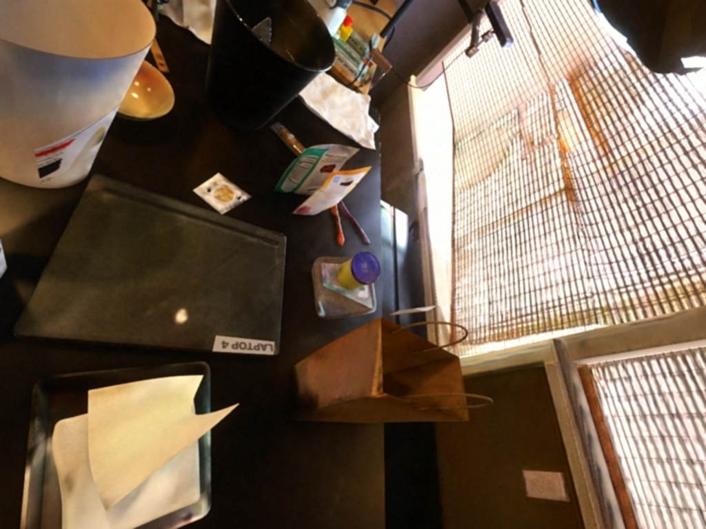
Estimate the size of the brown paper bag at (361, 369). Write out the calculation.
Physical size ≈ 34.3 cm
Edge pixels: (292, 369), (461, 369)
Size in pixels = 461 - 292 = 169 px
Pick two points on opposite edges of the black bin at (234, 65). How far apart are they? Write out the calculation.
Physical size ≈ 28.5 cm
Edge pixels: (208, 65), (333, 65)
Size in pixels = 333 - 208 = 125 px
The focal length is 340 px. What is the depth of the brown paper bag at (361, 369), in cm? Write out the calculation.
Depth = focal length · physical size / size in pixels = 340 · 34.3 / 169 = 69.0 cm
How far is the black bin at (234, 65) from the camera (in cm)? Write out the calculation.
Depth = focal length · physical size / size in pixels = 340 · 28.5 / 125 = 77.5 cm
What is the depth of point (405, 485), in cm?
136.4
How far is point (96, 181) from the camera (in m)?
0.597
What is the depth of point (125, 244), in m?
0.588
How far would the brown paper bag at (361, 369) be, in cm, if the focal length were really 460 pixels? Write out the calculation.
Depth = focal length · physical size / size in pixels = 460 · 34.3 / 169 = 93.4 cm
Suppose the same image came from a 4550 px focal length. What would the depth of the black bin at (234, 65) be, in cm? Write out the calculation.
Depth = focal length · physical size / size in pixels = 4550 · 28.5 / 125 = 1037.4 cm
